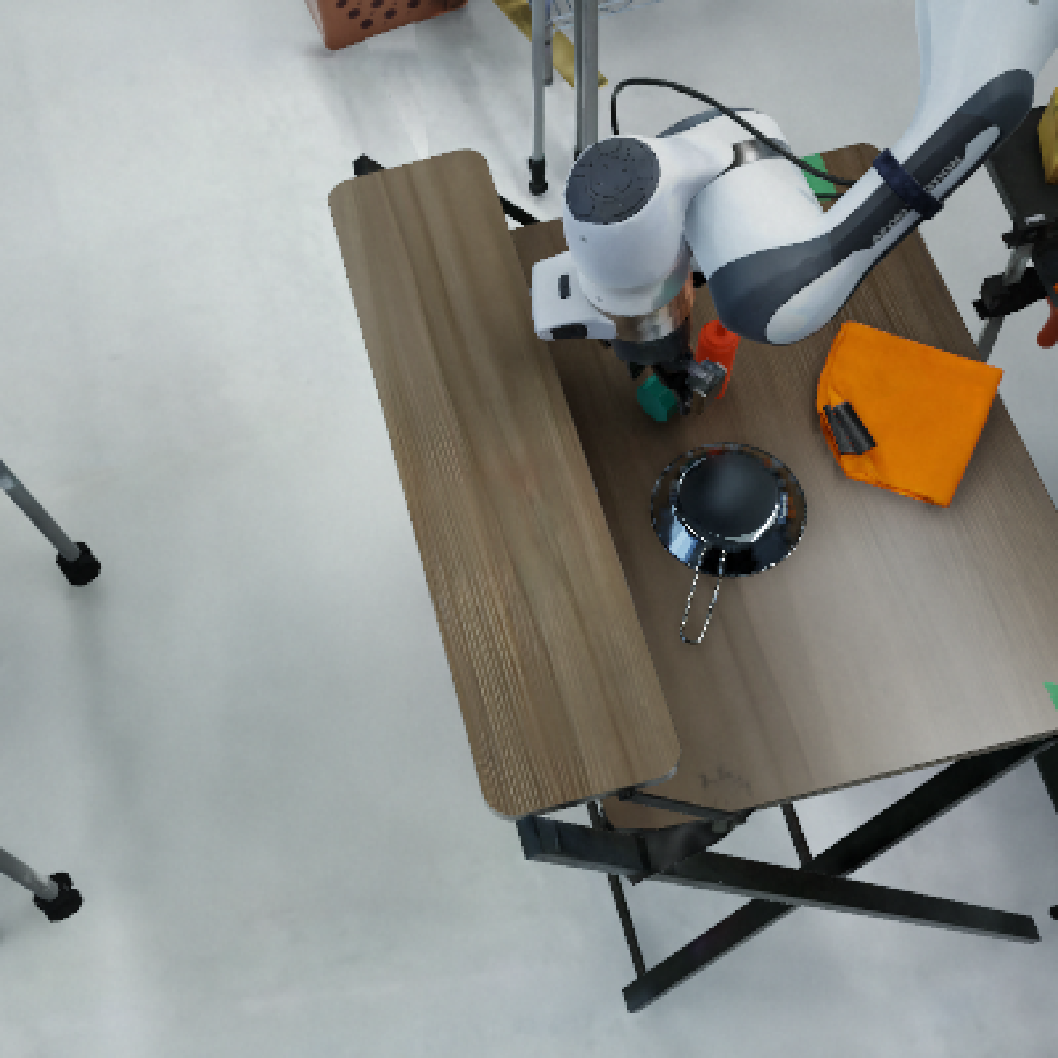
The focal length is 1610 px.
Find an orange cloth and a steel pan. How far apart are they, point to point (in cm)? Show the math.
Orange cloth: at (890, 427), depth ≈ 142.7 cm
Steel pan: at (741, 501), depth ≈ 139.9 cm
Offset in the image plane ≈ 15.2 cm
Depth offset = 142.7 - 139.9 = 2.8 cm
Straight-line distance = sqrt(offset in the image plane^2 + depth offset^2) = sqrt(15.2^2 + 2.8^2) = 15.5 cm
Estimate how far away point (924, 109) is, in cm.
106.9
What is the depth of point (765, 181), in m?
1.145
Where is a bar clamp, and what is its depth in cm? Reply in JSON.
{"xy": [1017, 294], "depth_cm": 152.9}
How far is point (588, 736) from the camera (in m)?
1.200
